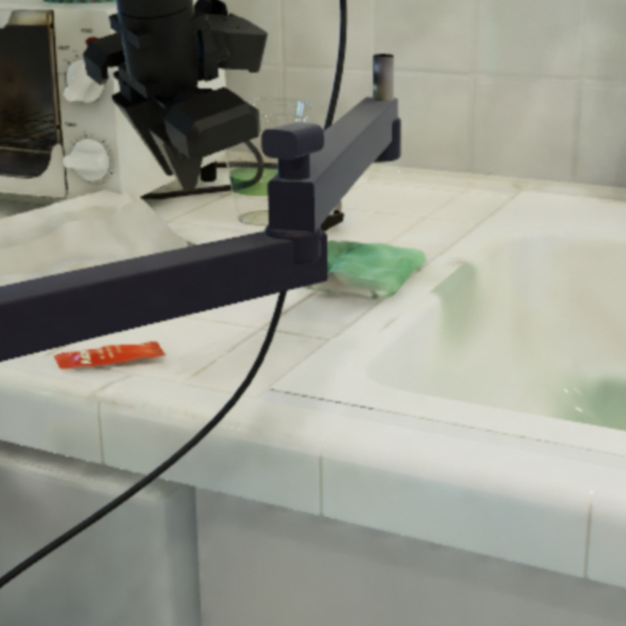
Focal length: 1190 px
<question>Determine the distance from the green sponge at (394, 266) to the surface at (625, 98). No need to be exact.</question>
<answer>About 36 centimetres</answer>
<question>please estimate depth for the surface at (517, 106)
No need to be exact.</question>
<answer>About 122 centimetres</answer>
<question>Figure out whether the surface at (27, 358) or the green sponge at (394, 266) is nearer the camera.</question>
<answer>The surface at (27, 358)</answer>
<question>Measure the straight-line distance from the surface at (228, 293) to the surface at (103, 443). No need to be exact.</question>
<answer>About 26 centimetres</answer>
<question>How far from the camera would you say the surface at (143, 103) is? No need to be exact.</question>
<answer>About 95 centimetres</answer>
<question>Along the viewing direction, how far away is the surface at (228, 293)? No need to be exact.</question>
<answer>About 54 centimetres</answer>
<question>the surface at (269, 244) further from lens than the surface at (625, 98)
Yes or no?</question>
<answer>No</answer>
